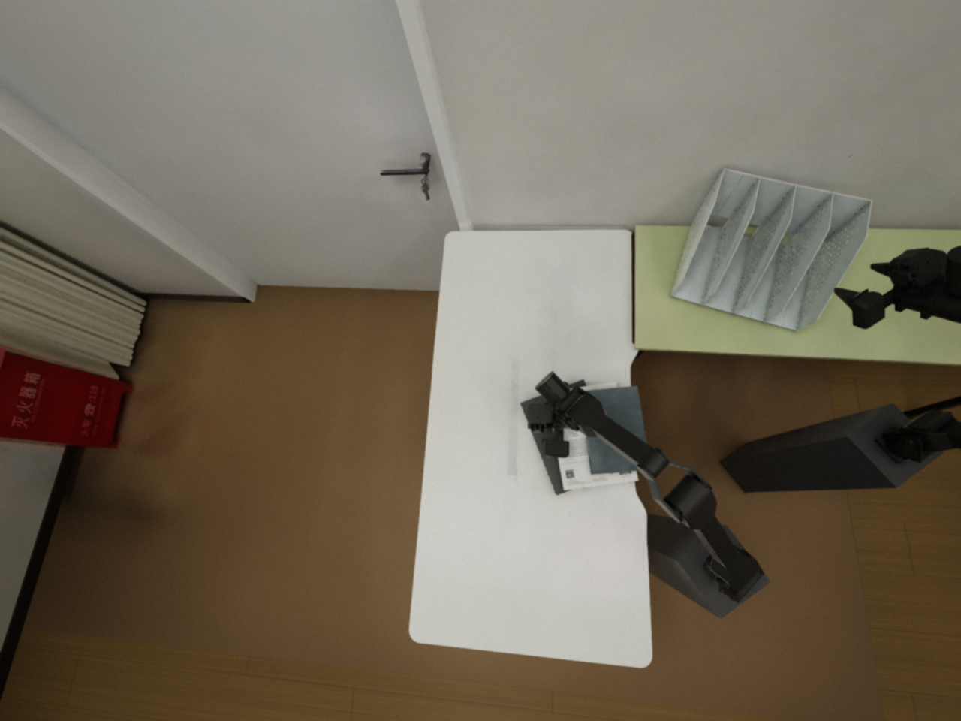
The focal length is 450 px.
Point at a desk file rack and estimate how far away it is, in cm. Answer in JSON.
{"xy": [745, 266], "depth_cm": 126.4}
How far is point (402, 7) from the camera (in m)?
0.809
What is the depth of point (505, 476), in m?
1.212
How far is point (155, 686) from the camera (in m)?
1.820
